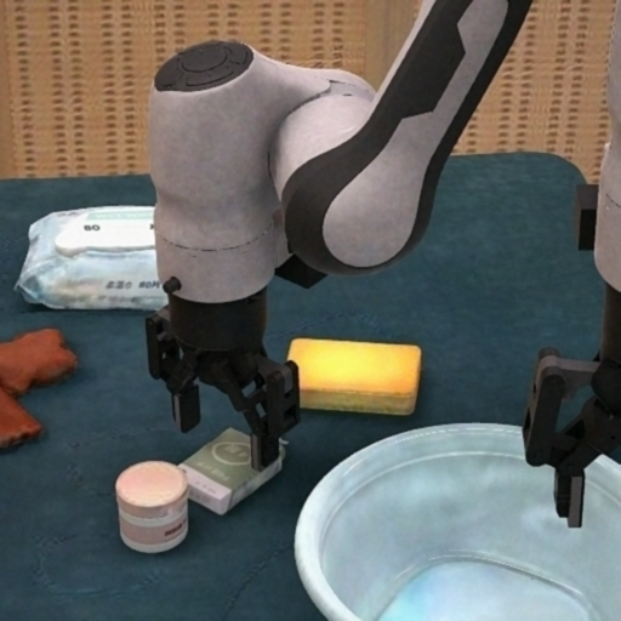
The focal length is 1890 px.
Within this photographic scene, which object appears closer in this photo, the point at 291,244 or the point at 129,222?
the point at 291,244

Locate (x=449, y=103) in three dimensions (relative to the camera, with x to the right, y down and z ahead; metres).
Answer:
(0.092, -0.137, 1.252)

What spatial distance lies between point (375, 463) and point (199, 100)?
0.997 ft

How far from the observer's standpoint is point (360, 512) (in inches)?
55.00

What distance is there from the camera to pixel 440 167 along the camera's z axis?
50.21 inches

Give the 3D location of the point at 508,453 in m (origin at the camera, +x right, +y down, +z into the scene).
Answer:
(0.149, 0.107, 1.419)

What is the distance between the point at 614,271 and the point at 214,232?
1.636 feet

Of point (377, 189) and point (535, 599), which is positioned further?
point (535, 599)

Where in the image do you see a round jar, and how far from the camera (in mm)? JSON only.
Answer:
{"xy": [165, 527], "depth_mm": 1443}

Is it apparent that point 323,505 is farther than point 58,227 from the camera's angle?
No

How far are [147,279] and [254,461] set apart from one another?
302 mm

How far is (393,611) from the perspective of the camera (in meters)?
1.392

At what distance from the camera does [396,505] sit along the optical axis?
1.421 m

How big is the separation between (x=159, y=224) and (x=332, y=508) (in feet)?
0.790

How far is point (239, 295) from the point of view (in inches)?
54.37

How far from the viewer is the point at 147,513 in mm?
1431

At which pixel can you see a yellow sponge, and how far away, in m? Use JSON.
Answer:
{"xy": [385, 372], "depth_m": 1.601}

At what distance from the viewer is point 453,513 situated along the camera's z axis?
1.441 m

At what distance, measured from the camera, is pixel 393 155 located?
1.256m
